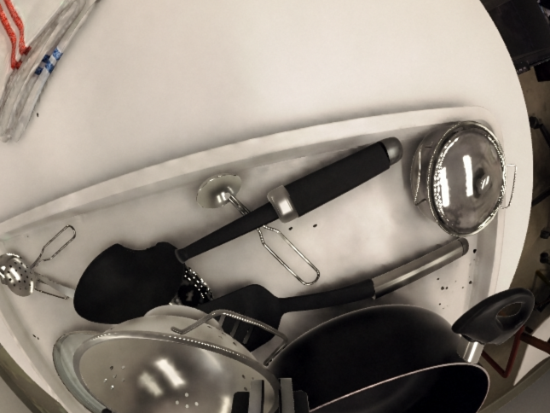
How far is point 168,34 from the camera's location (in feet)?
0.609

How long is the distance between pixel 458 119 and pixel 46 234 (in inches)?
16.45

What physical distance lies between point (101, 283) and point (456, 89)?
0.389 meters

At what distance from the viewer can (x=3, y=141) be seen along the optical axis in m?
0.187

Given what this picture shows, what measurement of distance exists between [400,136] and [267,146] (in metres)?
0.109

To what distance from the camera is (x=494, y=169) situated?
17.5 cm

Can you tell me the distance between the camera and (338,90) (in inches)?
7.98

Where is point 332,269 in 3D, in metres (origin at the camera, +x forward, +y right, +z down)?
(0.233, 0.051, 0.056)

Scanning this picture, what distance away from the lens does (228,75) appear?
19.7 centimetres

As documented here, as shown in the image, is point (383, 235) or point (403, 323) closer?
point (403, 323)

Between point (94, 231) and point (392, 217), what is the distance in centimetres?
28.0

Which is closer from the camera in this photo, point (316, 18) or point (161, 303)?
point (316, 18)

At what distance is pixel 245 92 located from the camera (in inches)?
7.92

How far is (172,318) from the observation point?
0.311 feet

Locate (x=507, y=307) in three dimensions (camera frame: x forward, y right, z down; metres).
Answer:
(1.121, 1.426, 0.601)

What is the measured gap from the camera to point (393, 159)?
195 mm

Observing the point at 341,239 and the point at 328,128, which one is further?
the point at 341,239
